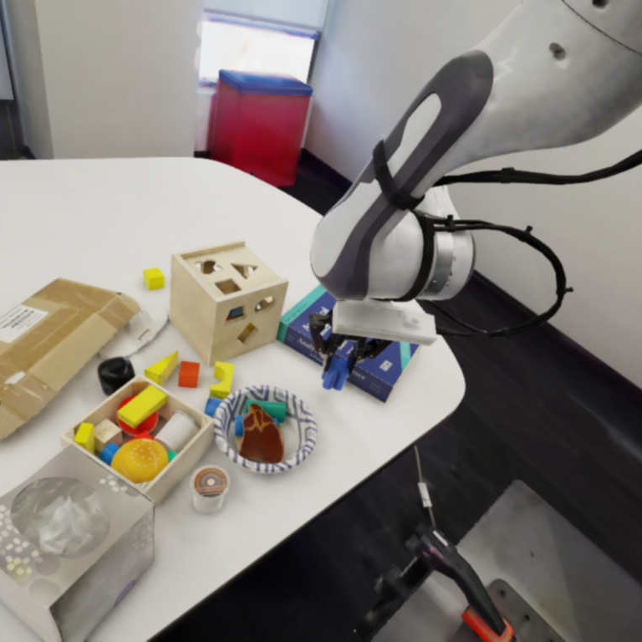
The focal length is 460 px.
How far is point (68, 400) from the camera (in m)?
0.654
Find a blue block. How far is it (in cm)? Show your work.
Position in the image: (338, 376)
Opposite edges: (328, 389), (341, 358)
Span in the image = √((341 − 328)² + (389 − 358)²) = 34 px
Real span ≈ 5.4 cm
Depth = focal length × real span ÷ span in the image = 460 × 5.4 ÷ 34 = 73.1 cm
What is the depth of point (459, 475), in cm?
165.6
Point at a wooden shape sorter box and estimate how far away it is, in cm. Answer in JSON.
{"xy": [189, 315], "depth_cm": 76.1}
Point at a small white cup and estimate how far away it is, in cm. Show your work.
Position in the image: (216, 478)
Opposite edges: (209, 464), (209, 514)
Span in the image = 514 − 464 = 50 px
Real span ≈ 6.1 cm
Depth = focal length × real span ÷ span in the image = 460 × 6.1 ÷ 50 = 56.1 cm
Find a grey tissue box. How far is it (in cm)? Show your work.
Position in the image: (58, 517)
Opposite edges: (4, 602), (120, 477)
Span in the image = √((120 − 4)² + (602 − 477)²) = 171 px
Real span ≈ 15.7 cm
Depth = focal length × real span ÷ span in the image = 460 × 15.7 ÷ 171 = 42.2 cm
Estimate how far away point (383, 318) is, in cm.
57.2
